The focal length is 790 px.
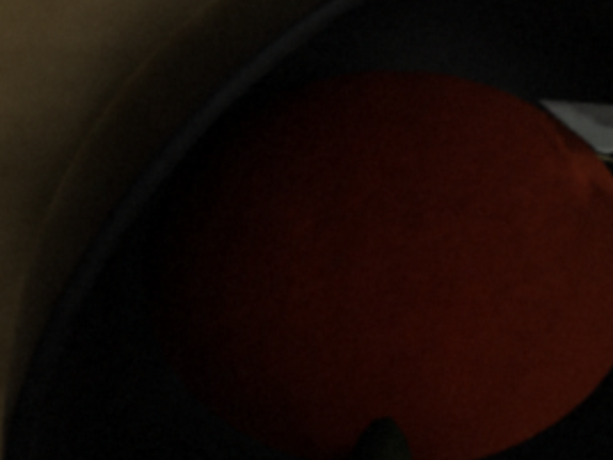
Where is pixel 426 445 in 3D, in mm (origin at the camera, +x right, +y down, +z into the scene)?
(18, 31, 121)

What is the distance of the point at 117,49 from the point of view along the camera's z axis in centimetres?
16.0

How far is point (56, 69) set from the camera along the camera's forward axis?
0.156 metres

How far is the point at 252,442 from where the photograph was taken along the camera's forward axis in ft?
0.709

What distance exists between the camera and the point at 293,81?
6.97 inches

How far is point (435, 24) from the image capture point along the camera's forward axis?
7.27 inches

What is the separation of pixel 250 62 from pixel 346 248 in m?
0.030

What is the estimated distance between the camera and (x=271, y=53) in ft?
0.317

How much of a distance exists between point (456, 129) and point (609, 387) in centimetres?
13.2

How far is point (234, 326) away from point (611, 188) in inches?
2.50

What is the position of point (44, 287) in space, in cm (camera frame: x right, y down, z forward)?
(-3.4, 0.7, 11.0)

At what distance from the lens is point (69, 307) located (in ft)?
0.336

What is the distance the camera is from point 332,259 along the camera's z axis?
11.1 centimetres
